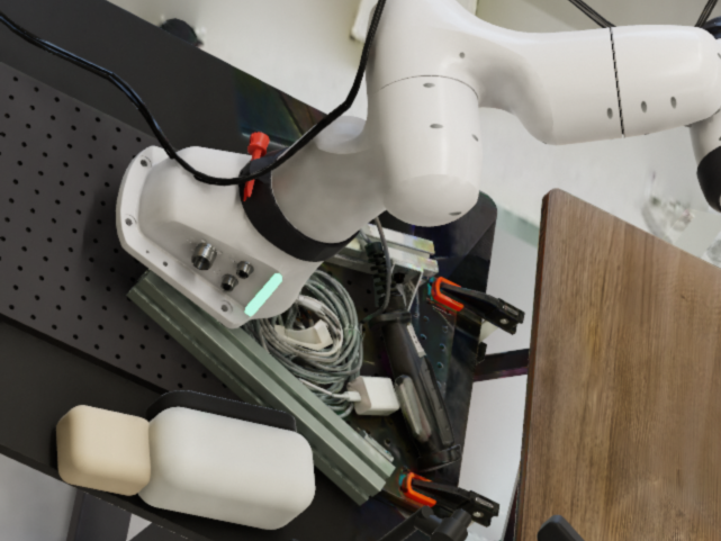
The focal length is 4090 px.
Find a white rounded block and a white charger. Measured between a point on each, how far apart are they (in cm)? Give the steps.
White rounded block: pixel (249, 471), depth: about 414.0 cm
White charger: pixel (371, 387), depth: about 435.2 cm
Gap across the image: about 14.1 cm
Depth gap = 435.2 - 414.0 = 21.2 cm
Total distance = sqrt(gap across the image^2 + depth gap^2) = sqrt(14.1^2 + 21.2^2) = 25.5 cm
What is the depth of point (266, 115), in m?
4.506
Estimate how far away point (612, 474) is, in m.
4.581
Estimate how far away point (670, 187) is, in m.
5.949
